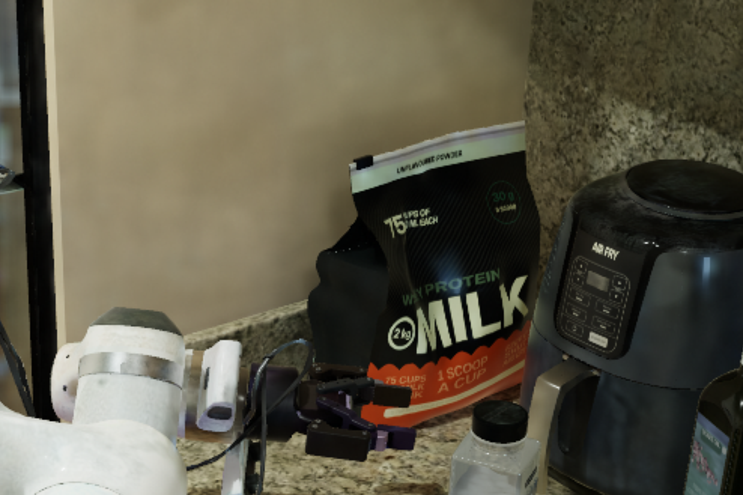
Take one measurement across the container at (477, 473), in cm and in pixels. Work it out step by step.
Physical span ≈ 9.0 cm
Edges: (449, 484), (535, 493)
Apparent span = √((535 − 449)² + (493 − 484)²) = 86 px
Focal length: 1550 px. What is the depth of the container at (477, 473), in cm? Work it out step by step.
Depth = focal length × physical span / apparent span = 1550 × 9.0 / 86 = 162.2 cm
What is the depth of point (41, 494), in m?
1.067
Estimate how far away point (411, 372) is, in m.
1.768
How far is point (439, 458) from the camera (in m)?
1.765
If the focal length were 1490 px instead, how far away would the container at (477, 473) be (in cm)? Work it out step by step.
Depth = focal length × physical span / apparent span = 1490 × 9.0 / 86 = 155.9 cm
